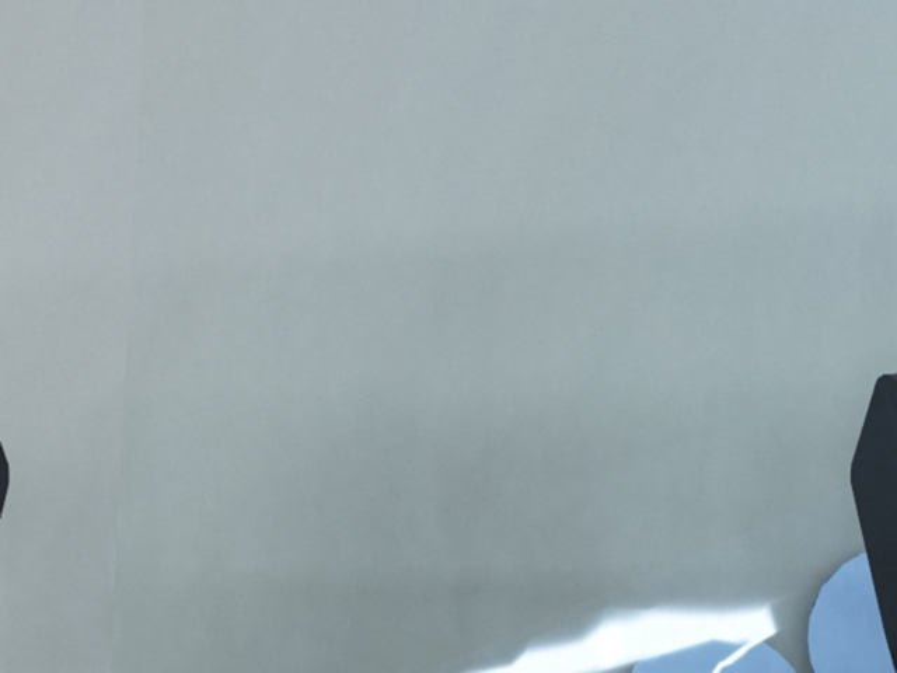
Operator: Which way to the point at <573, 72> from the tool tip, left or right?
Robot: right
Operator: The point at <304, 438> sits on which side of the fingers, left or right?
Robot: left
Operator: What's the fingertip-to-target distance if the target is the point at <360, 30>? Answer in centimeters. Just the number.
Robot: 10.4
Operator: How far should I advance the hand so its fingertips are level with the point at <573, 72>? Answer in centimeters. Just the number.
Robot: 8.8
